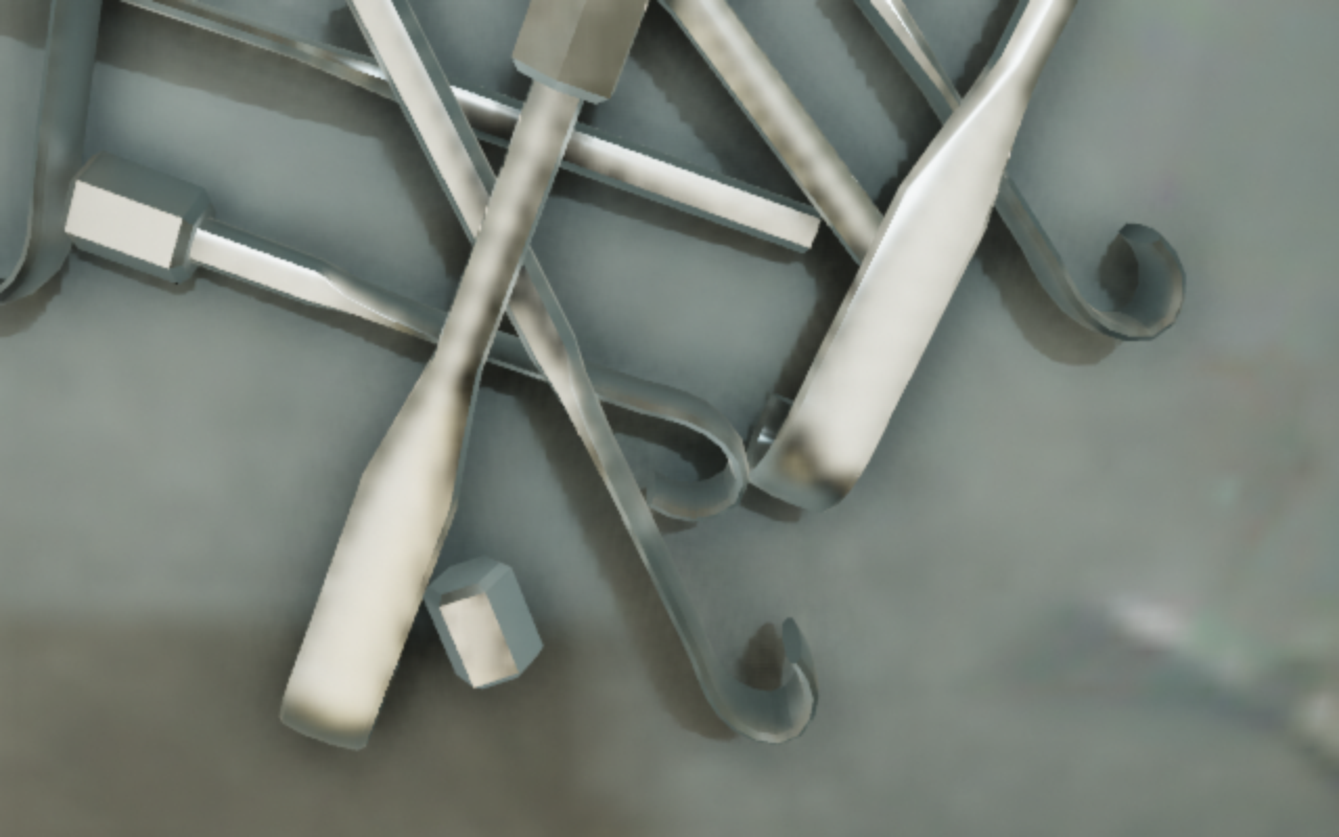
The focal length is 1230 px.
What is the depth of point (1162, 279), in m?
0.136
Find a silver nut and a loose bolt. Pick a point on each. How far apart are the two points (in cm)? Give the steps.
Silver nut: pixel (473, 628), depth ≈ 14.2 cm
Loose bolt: pixel (128, 214), depth ≈ 12.7 cm
Offset in the image plane ≈ 5.6 cm
Depth offset = 14.2 − 12.7 = 1.5 cm
Straight-line distance = √(offset in the image plane² + depth offset²) = √(5.6² + 1.5²) = 5.8 cm
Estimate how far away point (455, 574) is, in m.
0.146
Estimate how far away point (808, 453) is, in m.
0.134
